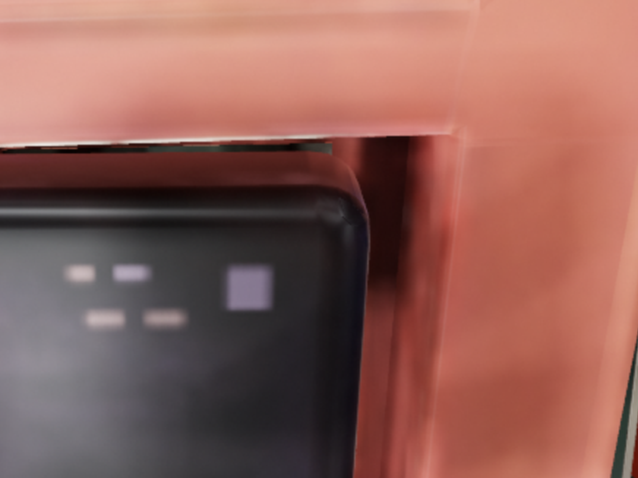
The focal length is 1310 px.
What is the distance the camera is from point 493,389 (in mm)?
138

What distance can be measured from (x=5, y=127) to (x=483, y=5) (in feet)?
0.144

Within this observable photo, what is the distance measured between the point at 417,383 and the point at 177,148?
35 mm

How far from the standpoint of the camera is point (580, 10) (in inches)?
4.79

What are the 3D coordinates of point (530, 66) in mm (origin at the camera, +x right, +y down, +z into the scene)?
(19, -15, 123)

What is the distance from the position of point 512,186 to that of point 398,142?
1.8 centimetres

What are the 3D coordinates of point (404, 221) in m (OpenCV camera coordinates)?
(0.009, -0.002, 0.145)

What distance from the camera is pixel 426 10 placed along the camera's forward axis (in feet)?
0.392

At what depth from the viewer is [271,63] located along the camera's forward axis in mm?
119

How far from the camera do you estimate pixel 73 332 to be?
130 millimetres

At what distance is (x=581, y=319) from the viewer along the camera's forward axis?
13.6cm

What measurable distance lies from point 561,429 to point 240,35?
0.055m

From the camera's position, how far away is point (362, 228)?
129 mm

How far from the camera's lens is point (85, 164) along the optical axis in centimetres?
13.1
